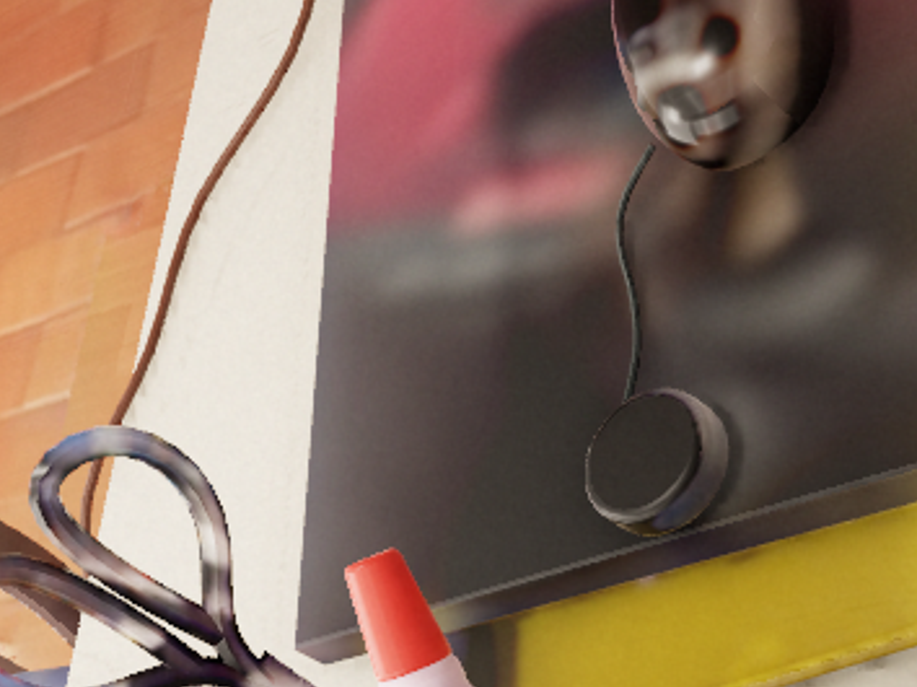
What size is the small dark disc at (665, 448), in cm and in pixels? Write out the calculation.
Actual size: about 3.7 cm
Edges: (616, 523), (698, 399)
Apparent size = sqrt((698 - 616)^2 + (523 - 399)^2) = 149 px
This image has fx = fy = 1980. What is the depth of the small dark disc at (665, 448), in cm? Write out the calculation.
Depth = focal length * actual size / apparent size = 1980 * 3.7 / 149 = 49.2 cm
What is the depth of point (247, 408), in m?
0.705
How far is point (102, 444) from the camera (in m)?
0.424
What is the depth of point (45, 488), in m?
0.423
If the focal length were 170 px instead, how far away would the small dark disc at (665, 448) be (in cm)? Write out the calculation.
Depth = focal length * actual size / apparent size = 170 * 3.7 / 149 = 4.2 cm
